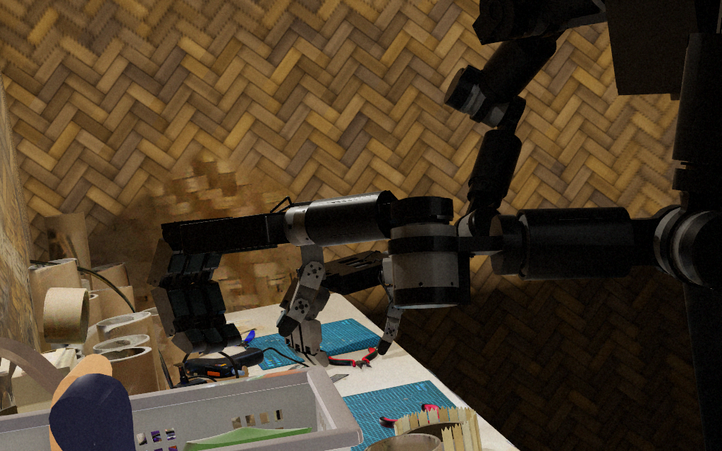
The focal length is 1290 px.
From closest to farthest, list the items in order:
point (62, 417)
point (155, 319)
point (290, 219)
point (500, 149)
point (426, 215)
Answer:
point (62, 417) → point (426, 215) → point (290, 219) → point (155, 319) → point (500, 149)

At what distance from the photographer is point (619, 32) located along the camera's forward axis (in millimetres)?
1766

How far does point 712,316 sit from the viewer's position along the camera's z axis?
167.0 centimetres

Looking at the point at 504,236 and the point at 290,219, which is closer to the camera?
the point at 504,236

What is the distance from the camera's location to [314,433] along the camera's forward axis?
1.021m

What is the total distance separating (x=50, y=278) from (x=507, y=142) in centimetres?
83.1

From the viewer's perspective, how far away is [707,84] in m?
1.223

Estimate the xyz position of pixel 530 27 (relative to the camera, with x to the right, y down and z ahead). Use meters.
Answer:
(0.267, -0.313, 2.028)

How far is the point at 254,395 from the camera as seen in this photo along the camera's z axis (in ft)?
4.137

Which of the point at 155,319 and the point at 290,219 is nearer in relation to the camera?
the point at 290,219

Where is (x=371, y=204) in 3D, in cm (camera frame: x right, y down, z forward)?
(1.1, -2.2, 130.0)

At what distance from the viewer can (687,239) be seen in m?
1.214

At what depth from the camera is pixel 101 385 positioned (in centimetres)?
118.1

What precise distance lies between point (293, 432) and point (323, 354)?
35.77 inches

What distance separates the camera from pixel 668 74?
1.633 meters

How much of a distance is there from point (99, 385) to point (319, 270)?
34.7cm

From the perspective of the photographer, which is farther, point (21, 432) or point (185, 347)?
point (185, 347)

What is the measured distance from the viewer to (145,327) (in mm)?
1966

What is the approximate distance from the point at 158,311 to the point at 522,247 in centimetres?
42.8

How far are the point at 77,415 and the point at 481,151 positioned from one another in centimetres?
127.0

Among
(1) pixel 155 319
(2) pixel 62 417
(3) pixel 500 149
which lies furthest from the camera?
(3) pixel 500 149

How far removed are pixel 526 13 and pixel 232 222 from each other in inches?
32.43

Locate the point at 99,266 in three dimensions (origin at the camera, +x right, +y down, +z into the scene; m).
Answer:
(-0.559, 0.088, 2.754)
